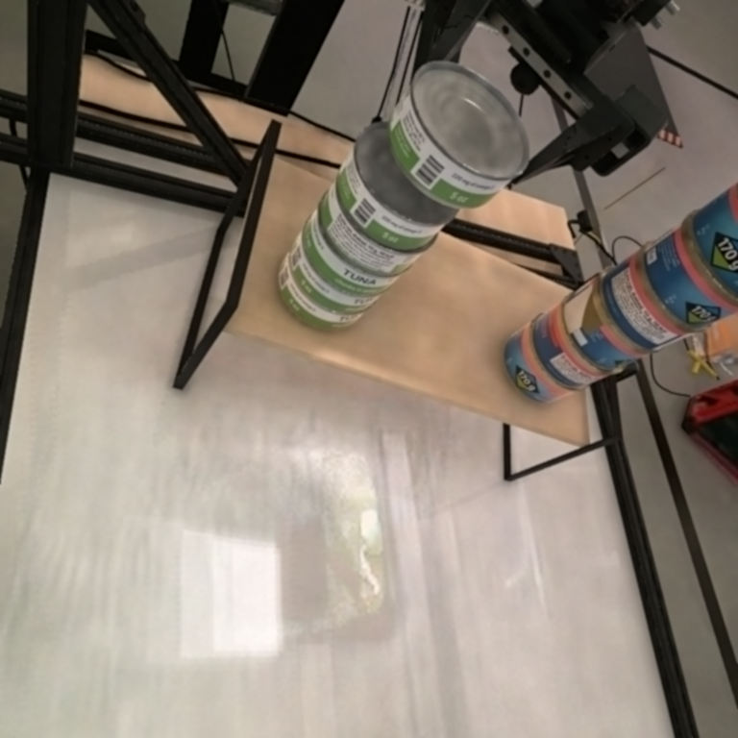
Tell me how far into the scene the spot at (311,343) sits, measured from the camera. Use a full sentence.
By my estimate, the spot at (311,343) is 19.8 inches from the camera.
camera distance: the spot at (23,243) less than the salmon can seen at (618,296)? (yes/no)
No.
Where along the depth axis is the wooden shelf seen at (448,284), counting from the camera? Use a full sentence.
From the lens, the wooden shelf seen at (448,284) is about 24.0 inches away.
